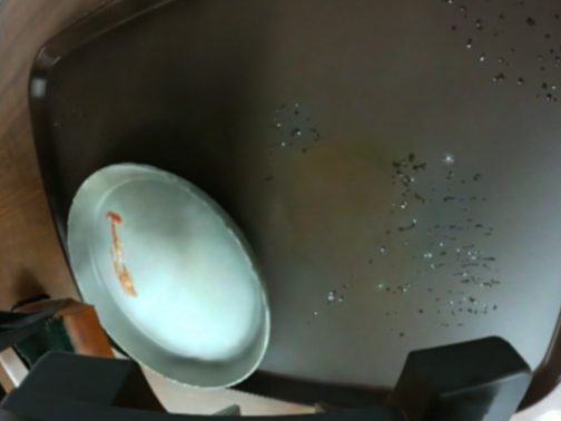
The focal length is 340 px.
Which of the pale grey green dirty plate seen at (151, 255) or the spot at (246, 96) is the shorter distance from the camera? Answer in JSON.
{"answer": "spot at (246, 96)"}
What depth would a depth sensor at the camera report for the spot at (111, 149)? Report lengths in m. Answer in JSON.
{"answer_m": 0.227}
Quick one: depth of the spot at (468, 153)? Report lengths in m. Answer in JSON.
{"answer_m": 0.149}
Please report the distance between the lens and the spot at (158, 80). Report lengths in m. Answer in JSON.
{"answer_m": 0.195}
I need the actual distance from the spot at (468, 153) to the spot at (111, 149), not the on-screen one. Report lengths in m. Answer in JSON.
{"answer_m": 0.231}
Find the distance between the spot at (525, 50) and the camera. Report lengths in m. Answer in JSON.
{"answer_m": 0.122}
